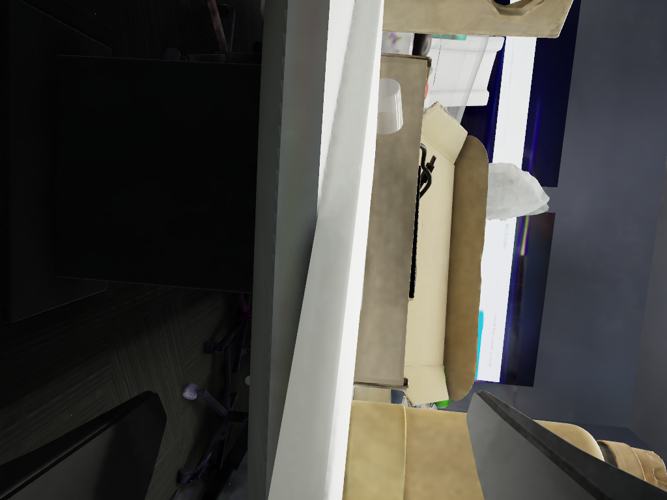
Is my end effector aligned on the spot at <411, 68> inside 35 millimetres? no
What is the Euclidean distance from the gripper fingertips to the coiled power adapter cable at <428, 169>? 357 millimetres, roughly.
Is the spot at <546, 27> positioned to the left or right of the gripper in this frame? I'm going with right.
